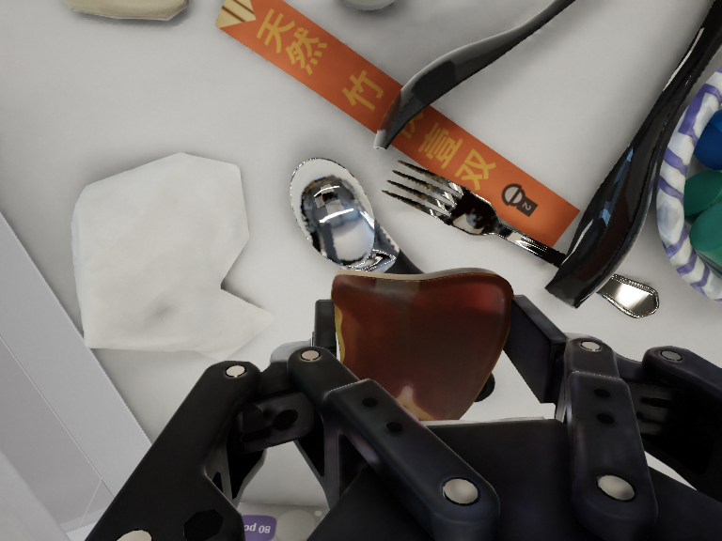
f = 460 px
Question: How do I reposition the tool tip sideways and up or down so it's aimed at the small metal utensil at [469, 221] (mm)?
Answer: right 49; up 10

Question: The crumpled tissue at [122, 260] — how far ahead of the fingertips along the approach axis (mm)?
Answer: 58

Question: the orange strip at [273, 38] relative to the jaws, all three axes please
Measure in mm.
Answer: left 59; up 106; forward 107

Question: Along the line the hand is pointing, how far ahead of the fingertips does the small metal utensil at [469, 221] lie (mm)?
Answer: 101

